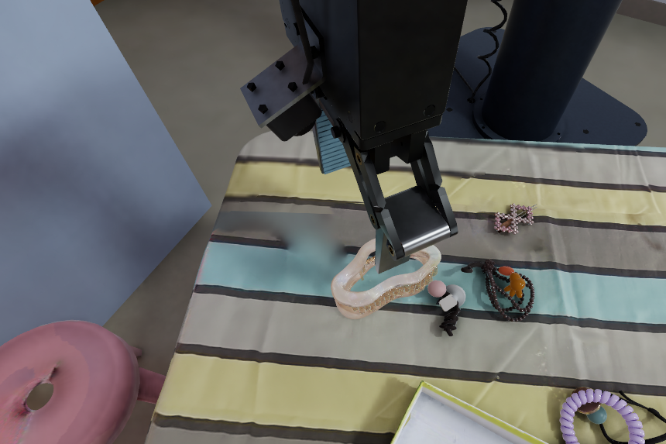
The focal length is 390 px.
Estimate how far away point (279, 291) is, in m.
0.341
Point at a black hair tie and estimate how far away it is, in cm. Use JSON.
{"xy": [456, 295], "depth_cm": 33.1}
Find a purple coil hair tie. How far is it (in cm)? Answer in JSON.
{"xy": [637, 435], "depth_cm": 27.5}
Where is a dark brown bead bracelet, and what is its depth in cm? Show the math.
Pixel: (516, 281)
Endpoints: (484, 263), (529, 313)
Apparent size = sqrt((529 - 484)**2 + (313 - 263)**2) = 67 px
Actual size ~ 5.7 cm
Depth = focal length * actual size / apparent size = 390 * 5.7 / 67 = 33.2 cm
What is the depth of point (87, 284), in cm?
76.4
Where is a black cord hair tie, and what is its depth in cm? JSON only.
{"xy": [590, 410], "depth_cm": 28.9}
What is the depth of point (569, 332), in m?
0.333
